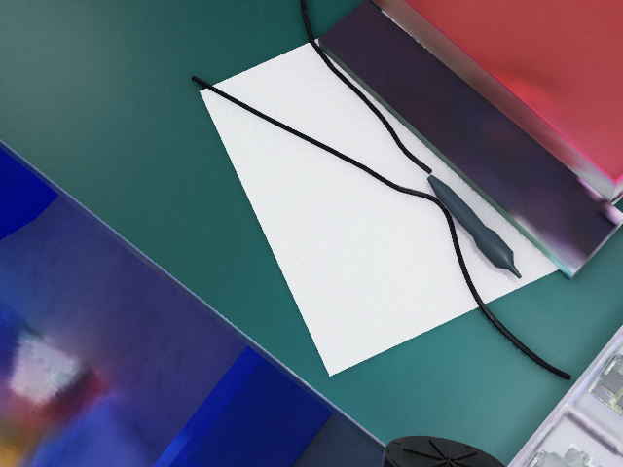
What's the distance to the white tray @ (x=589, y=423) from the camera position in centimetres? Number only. 73.0
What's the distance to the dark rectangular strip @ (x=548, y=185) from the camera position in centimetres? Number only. 88.2
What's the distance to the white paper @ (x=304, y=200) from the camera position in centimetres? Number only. 92.1
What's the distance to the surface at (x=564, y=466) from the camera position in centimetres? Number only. 72.6
